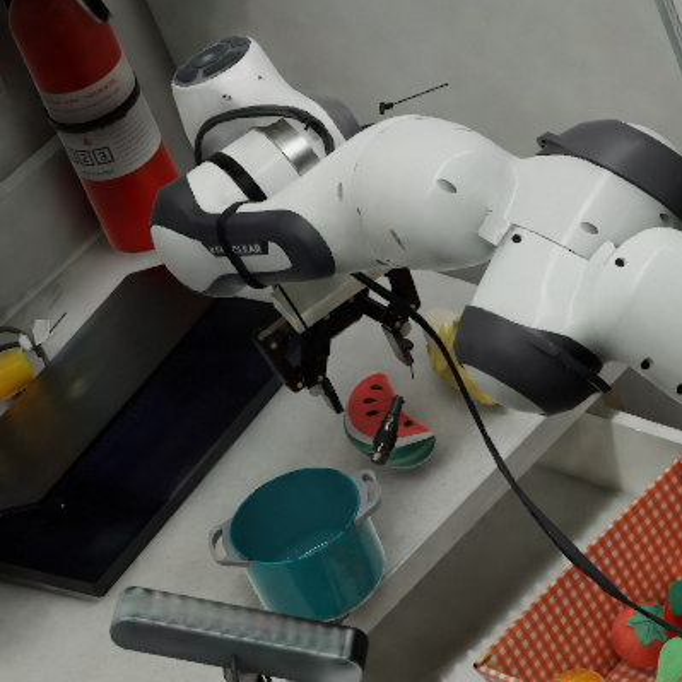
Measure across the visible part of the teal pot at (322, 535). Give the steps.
Actual size ≈ 14.1 cm
Edges: (208, 545), (382, 545)
Size in the image = 382 - 208 = 174 px
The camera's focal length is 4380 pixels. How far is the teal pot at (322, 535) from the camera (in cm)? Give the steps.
Distance from the camera = focal length × actual size / size in the image = 4380 × 14.1 / 174 = 354.9 cm
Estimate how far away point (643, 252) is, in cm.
297.4
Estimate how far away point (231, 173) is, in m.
3.350
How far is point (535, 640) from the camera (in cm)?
359.1
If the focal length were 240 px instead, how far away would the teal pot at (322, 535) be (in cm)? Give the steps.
Distance from the camera = focal length × actual size / size in the image = 240 × 14.1 / 174 = 19.4 cm
